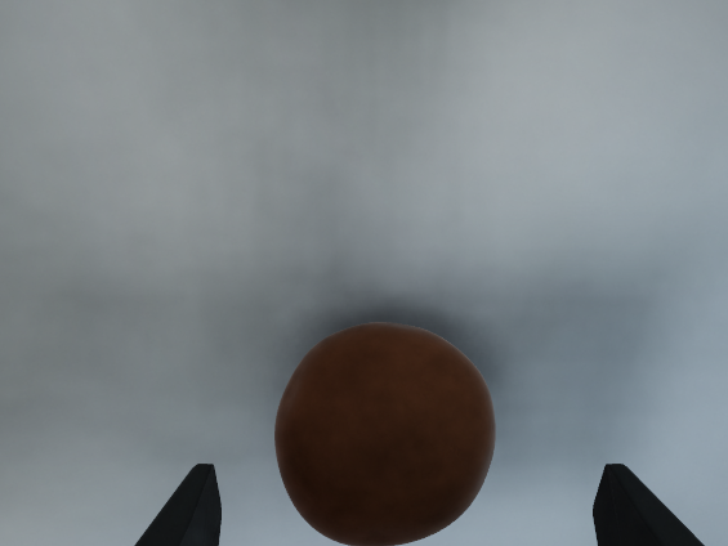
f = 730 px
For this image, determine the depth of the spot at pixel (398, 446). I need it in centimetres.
The distance between the lens and the spot at pixel (398, 446) is 11.8cm.
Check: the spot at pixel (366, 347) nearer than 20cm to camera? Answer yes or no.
Yes.
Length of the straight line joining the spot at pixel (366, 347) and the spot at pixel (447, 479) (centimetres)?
Going straight from the spot at pixel (366, 347) to the spot at pixel (447, 479) covers 2.6cm.
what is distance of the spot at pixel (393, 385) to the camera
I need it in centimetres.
The spot at pixel (393, 385) sits 12.1cm from the camera.
